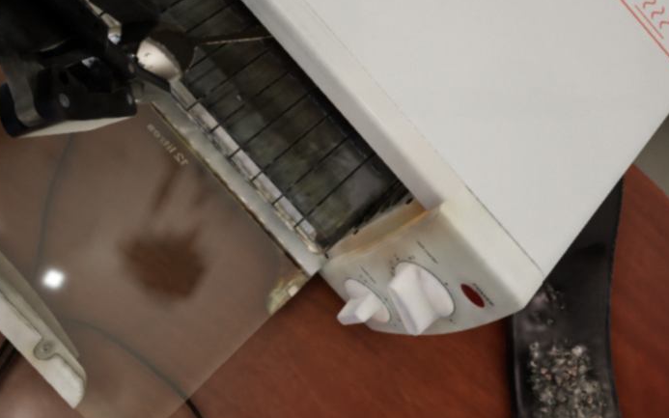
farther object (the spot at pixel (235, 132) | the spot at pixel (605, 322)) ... The spot at pixel (605, 322).
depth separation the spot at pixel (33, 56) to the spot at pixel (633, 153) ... 2.3 inches.
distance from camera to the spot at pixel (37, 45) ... 8.0 inches.
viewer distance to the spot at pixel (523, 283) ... 8.9 inches.
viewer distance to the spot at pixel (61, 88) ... 8.1 inches.
